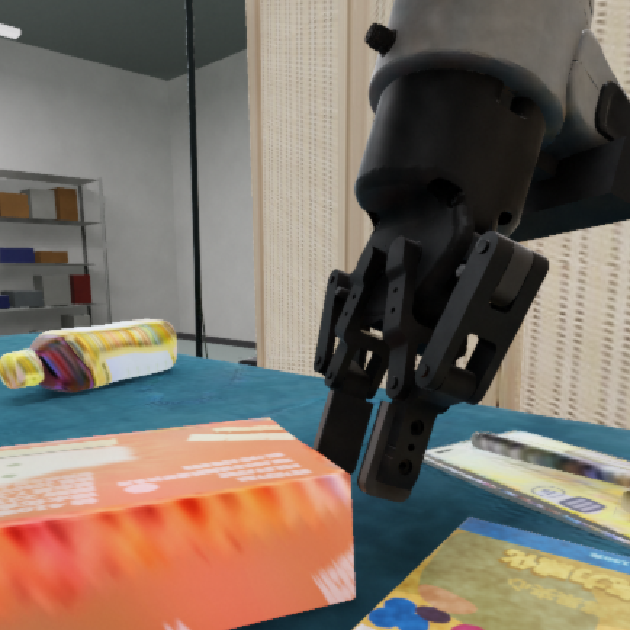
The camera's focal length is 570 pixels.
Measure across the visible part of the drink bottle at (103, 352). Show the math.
Actual size ≈ 6.3 cm
Edge pixels: (100, 325), (107, 383)
Size in pixels = √((107 - 100)² + (383 - 325)²) = 58 px
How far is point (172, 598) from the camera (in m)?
0.186
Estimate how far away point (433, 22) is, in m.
0.227
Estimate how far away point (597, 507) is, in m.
0.282
